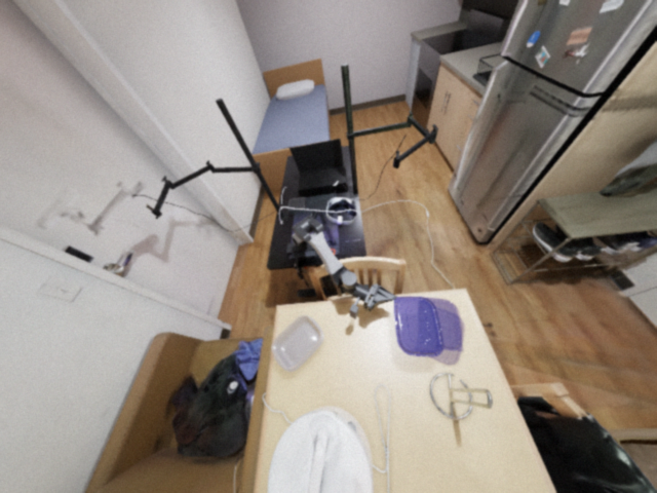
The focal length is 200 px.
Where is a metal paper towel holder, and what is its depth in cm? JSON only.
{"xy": [468, 389], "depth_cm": 57.1}
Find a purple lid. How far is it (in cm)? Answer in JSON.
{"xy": [419, 332], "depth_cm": 71.9}
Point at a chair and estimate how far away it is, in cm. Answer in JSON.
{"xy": [562, 401], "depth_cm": 60.1}
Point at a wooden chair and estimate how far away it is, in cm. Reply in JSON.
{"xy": [352, 263], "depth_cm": 98.3}
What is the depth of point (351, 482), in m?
0.481
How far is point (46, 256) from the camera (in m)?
0.778
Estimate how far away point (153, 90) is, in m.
1.315
